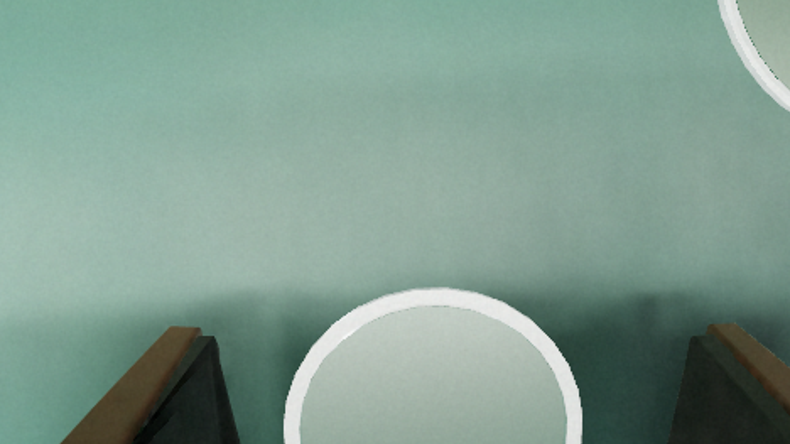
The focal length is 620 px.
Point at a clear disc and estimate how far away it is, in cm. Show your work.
Location: (476, 416)
Opposite edges: (284, 424), (581, 424)
Size in pixels = 581 - 284 = 297 px
Real size ≈ 4.7 cm
Depth = focal length × real size / size in pixels = 620 × 4.7 / 297 = 9.8 cm
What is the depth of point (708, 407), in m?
0.07
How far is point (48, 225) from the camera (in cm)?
9.2
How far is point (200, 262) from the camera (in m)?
0.09
